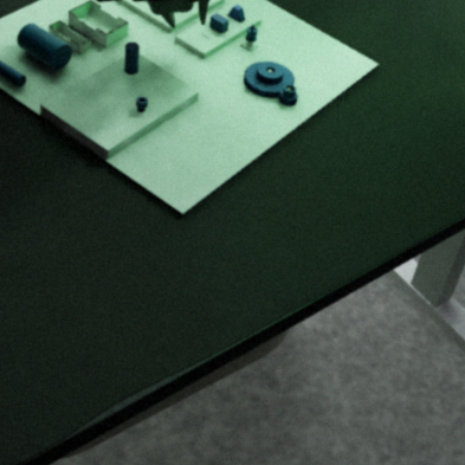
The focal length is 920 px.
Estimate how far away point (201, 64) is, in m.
1.151
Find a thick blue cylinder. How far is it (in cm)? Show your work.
Pixel: (39, 49)
Edges: (20, 30), (68, 61)
Apparent size = √((68 - 20)² + (61 - 30)²) = 57 px
Physical size ≈ 6.6 cm
Distance from the camera = focal length × physical size / apparent size = 920 × 6.6 / 57 = 106.5 cm
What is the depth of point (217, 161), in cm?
103.1
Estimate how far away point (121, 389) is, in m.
0.811
